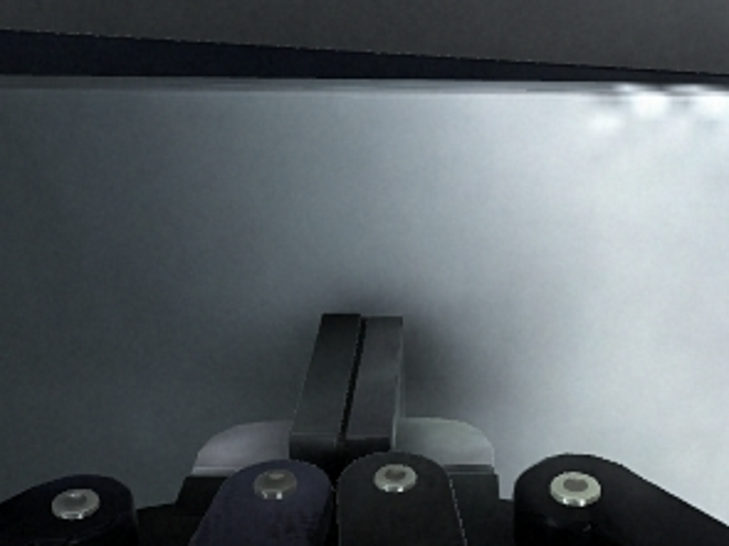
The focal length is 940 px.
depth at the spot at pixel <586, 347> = 141 millimeters
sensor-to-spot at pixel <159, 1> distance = 365 millimeters
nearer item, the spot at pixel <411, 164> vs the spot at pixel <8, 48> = the spot at pixel <411, 164>
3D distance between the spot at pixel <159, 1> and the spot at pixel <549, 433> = 271 millimeters
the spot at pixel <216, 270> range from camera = 138 millimeters
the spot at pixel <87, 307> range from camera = 144 millimeters
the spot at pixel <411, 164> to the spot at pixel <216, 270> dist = 34 millimeters
